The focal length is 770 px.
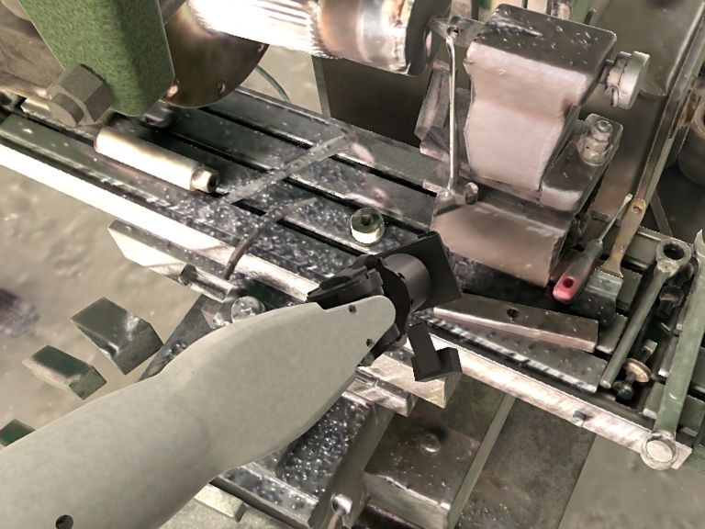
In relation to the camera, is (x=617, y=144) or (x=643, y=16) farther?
(x=643, y=16)

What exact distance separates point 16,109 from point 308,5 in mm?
654

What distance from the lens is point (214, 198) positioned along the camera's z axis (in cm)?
102.4

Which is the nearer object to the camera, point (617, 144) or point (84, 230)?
point (617, 144)

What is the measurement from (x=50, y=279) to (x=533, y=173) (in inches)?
70.55

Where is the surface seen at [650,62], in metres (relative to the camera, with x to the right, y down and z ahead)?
(0.438, -0.296, 1.127)

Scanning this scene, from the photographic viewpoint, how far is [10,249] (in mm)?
2302

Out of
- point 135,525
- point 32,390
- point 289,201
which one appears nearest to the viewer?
point 135,525

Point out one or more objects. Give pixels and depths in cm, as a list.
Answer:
- thin metal strip [330, 150]: 104.7 cm
- thin curved rod [242, 244]: 97.5 cm
- short hollow cylinder [365, 236]: 93.9 cm
- red handled screwdriver [565, 284]: 87.4 cm
- metal cylinder [128, 143]: 104.4 cm
- large wrench [668, 421]: 79.1 cm

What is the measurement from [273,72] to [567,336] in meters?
1.98

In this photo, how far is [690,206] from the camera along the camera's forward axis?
2.15 metres

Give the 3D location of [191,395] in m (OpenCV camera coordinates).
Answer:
(-0.112, 0.091, 0.531)

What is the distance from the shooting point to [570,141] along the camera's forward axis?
814mm

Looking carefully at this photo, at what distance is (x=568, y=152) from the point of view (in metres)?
0.80

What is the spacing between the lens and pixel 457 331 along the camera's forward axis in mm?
889

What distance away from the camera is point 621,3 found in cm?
120.2

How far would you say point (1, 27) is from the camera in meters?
1.08

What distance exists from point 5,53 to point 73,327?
113.9 centimetres
